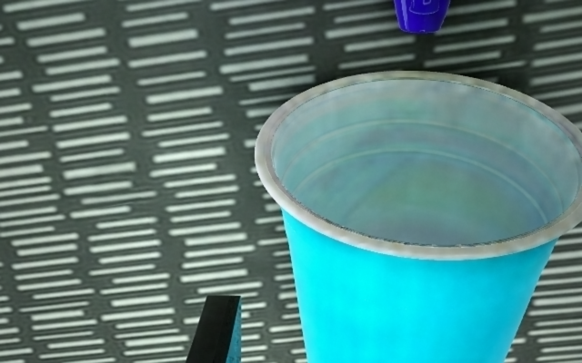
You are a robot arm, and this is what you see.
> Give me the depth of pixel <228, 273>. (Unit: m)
About 0.285 m from the camera.
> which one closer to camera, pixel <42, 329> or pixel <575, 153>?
That would be pixel <575, 153>.
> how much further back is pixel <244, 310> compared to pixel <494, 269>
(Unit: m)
Around 0.114 m deeper.
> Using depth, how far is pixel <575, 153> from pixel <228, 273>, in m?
Best guess: 0.142 m.
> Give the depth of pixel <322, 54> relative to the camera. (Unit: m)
Around 0.243 m.
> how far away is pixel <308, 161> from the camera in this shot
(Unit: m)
The camera is 0.237 m from pixel <308, 161>.
